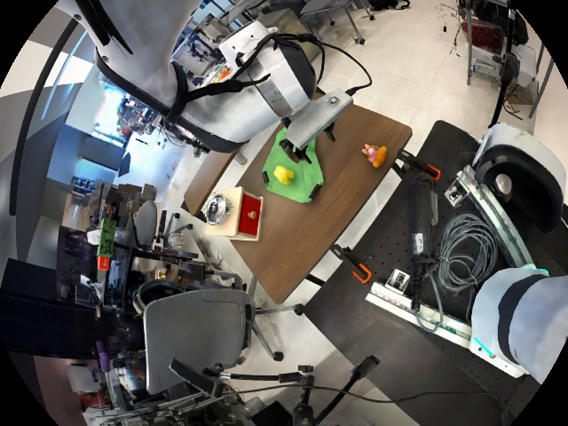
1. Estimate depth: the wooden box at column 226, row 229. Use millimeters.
613 mm
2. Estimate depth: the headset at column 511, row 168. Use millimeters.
223 mm
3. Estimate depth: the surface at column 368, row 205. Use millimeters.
1205 mm
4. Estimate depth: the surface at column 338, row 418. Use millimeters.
893 mm
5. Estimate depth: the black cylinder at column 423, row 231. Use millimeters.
333 mm
